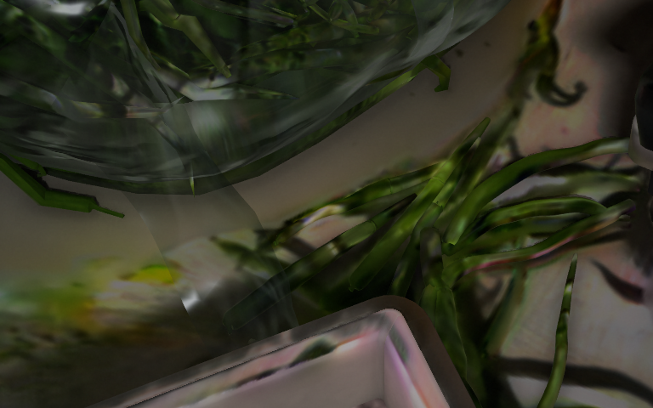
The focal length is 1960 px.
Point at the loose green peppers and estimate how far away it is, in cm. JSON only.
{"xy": [571, 235], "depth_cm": 127.5}
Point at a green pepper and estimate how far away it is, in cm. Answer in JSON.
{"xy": [477, 202], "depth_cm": 127.9}
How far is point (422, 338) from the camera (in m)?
0.97
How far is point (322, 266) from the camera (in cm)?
127.0
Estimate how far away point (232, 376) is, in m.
0.95
